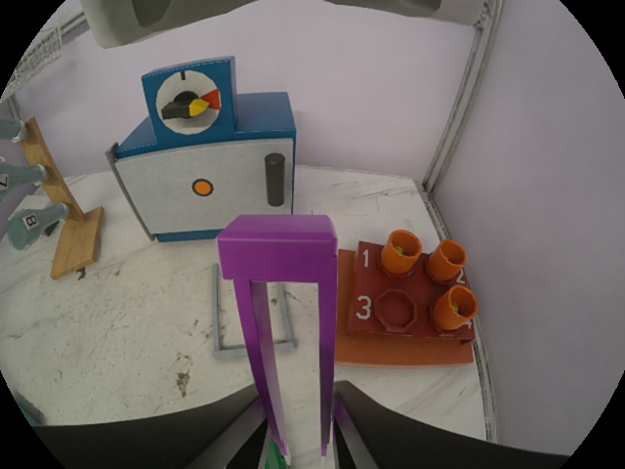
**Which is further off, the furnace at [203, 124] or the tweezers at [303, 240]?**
The furnace

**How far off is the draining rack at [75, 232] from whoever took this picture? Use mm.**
268 millimeters

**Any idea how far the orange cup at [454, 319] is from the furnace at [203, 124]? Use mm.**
288 millimeters

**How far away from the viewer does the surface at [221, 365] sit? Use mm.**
204 millimeters

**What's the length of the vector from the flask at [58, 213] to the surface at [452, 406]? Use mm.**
596 millimeters

